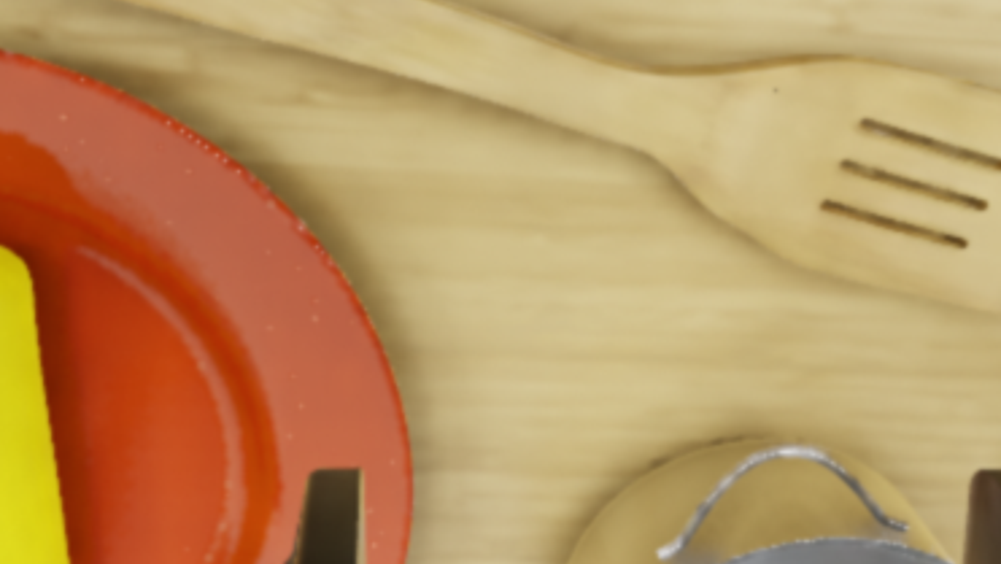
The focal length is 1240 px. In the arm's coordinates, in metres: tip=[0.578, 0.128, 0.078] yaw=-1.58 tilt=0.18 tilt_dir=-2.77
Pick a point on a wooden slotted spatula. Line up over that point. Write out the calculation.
Wooden slotted spatula: at (737, 157)
Where the gripper would land: (486, 116)
Error right in the image ≈ 0.064 m
Error up in the image ≈ -0.009 m
Image right, in the arm's axes = (cos(yaw), sin(yaw)) = (cos(-1.58), sin(-1.58)) = (-0.009, -1.000)
Image up, in the arm's axes = (-sin(yaw), cos(yaw)) = (1.000, -0.009)
Move = error right × image right + error up × image up = 0.064 × (-0.009, -1.000) + (-0.009) × (1.000, -0.009) = (-0.010, -0.064) m
Goal = tip + move = (0.578, 0.128) + (-0.010, -0.064) = (0.568, 0.064) m
Length of the move = √((-0.010)² + (-0.064)²) = 0.065 m
Already lined up (within 0.02 m)? 0.065 ≥ 0.02, so no
